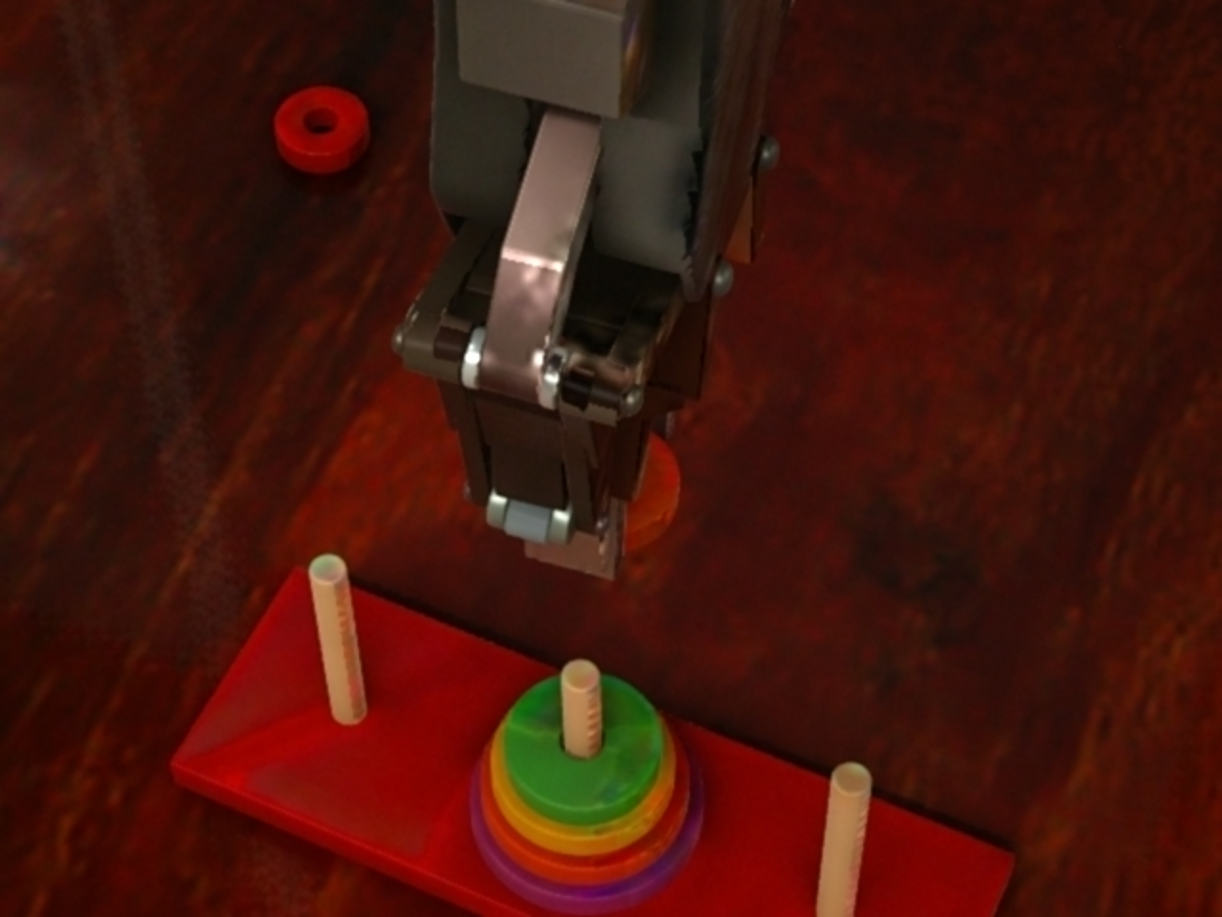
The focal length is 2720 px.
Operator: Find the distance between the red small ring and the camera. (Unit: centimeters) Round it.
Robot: It's 73 cm away.
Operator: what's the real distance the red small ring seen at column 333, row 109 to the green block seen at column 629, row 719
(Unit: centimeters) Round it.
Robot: That's roughly 23 cm.
